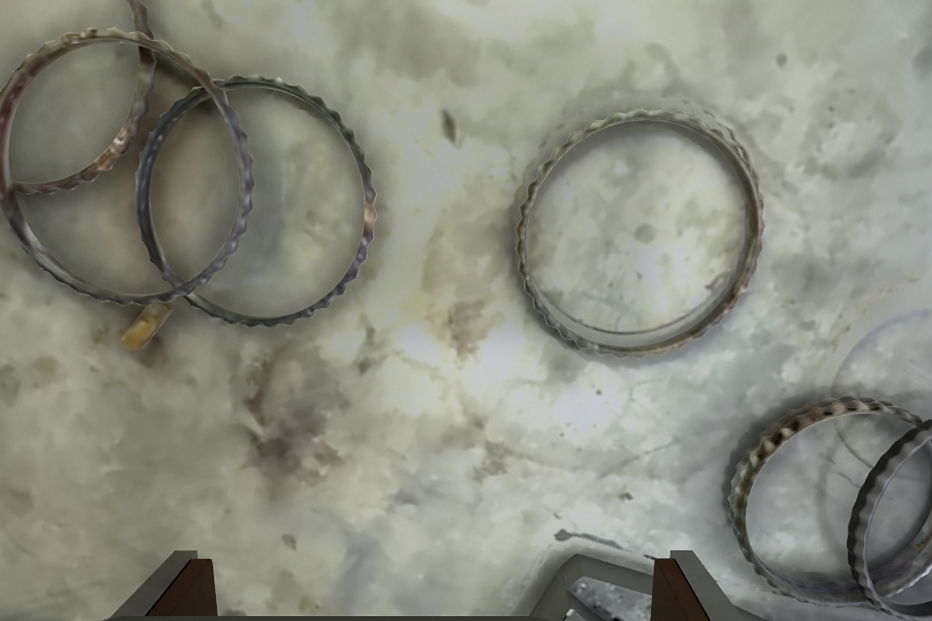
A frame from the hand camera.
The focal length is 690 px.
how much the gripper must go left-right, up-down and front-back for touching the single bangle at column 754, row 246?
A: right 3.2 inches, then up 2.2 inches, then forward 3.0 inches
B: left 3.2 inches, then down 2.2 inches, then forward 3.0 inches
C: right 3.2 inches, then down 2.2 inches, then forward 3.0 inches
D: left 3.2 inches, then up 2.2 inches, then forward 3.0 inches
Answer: A
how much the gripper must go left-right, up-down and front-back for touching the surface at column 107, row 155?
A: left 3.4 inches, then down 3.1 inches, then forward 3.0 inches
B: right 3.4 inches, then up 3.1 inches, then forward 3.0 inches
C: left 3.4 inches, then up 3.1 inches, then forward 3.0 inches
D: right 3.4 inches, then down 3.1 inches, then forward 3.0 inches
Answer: C
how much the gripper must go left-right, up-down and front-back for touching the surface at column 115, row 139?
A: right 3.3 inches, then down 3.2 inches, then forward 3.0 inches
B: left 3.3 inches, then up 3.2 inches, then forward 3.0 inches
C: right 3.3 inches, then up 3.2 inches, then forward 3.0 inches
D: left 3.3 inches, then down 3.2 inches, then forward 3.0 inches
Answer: B
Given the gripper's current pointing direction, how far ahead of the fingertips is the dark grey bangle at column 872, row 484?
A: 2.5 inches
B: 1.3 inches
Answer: A
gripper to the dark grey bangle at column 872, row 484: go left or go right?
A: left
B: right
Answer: B
